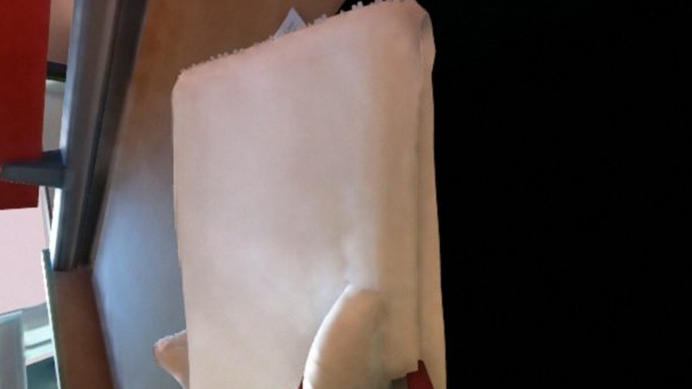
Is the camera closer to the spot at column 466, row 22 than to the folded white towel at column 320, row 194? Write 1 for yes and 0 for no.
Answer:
0
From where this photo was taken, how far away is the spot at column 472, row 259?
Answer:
11.8 cm
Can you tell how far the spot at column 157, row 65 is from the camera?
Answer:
37.2 cm
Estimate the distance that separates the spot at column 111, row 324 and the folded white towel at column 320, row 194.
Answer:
73.8 cm
